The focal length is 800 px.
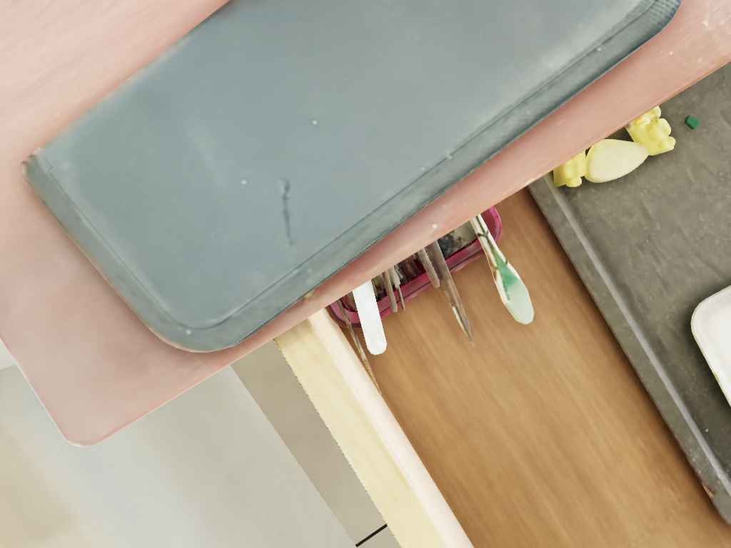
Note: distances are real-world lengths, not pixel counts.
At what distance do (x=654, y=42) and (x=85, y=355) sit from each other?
21.7cm

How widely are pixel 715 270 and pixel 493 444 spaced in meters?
0.153

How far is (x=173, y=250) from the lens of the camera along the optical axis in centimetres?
24.4

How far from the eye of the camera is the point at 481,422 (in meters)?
0.434

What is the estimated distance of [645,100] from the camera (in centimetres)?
26.6

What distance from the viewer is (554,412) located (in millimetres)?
435

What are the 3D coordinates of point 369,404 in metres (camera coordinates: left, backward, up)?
(-0.002, -0.333, -0.055)

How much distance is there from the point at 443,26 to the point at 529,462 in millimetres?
270

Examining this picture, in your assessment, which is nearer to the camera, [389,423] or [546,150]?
[546,150]

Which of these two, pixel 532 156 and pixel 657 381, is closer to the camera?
pixel 532 156

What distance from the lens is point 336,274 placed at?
26.6cm

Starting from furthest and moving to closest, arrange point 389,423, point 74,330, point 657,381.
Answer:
point 657,381, point 389,423, point 74,330

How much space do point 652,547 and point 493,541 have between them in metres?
0.087

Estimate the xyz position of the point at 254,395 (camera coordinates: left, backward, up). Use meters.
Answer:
(0.163, -1.167, -0.178)

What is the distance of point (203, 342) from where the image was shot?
244 mm

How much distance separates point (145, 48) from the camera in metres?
0.264

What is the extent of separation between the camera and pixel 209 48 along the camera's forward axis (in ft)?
0.798

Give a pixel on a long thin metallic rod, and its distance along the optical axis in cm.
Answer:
(354, 335), 39.5 cm
